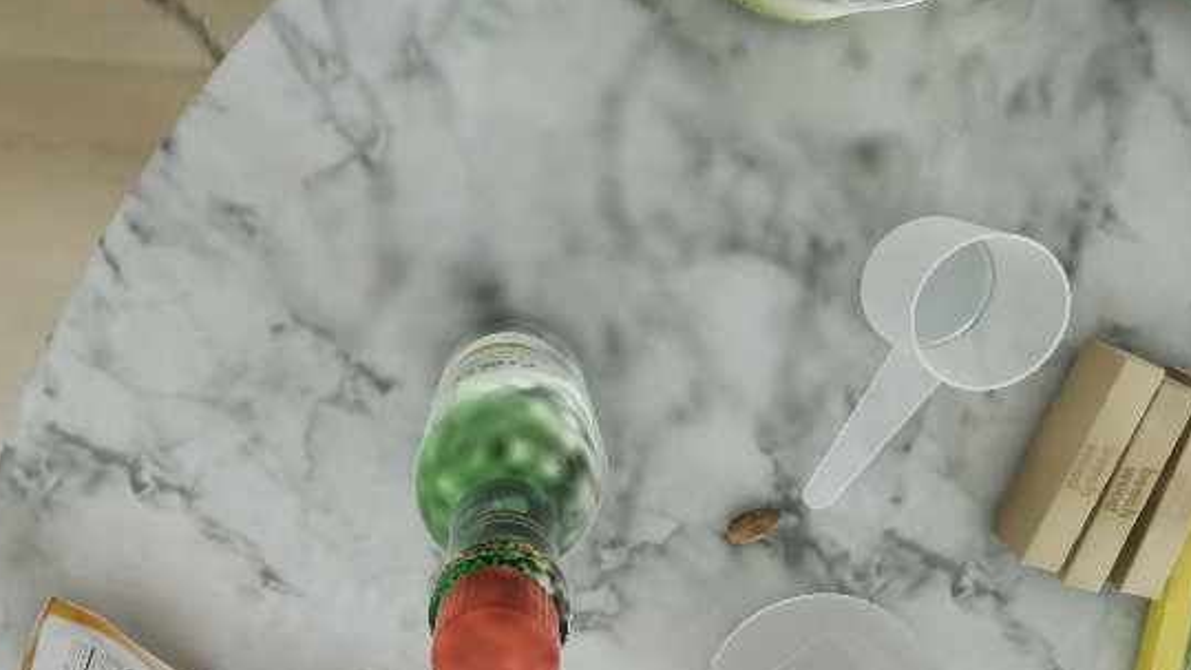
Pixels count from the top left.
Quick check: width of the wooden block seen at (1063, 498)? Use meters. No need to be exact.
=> 0.03
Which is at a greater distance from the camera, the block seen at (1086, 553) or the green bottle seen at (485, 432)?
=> block
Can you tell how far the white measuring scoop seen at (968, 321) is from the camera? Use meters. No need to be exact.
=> 0.34
